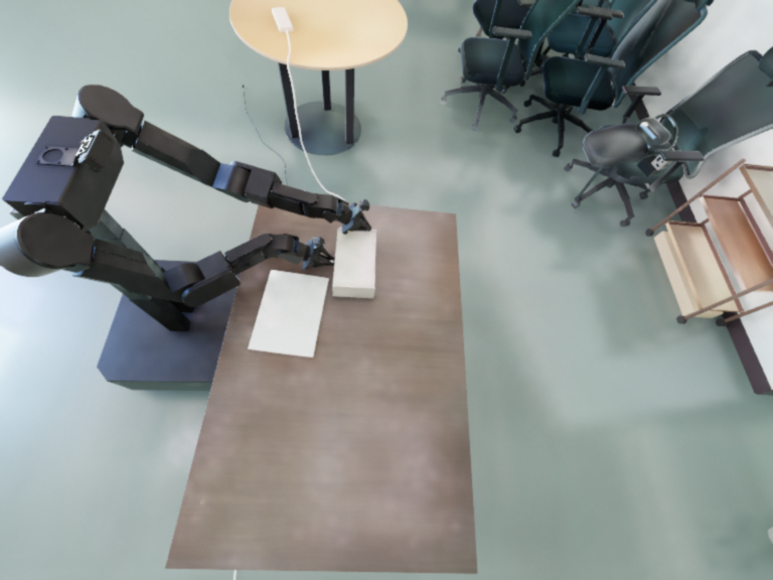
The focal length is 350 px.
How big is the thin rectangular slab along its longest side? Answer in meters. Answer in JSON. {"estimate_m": 0.29}
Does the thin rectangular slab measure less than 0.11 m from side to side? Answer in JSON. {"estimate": false}
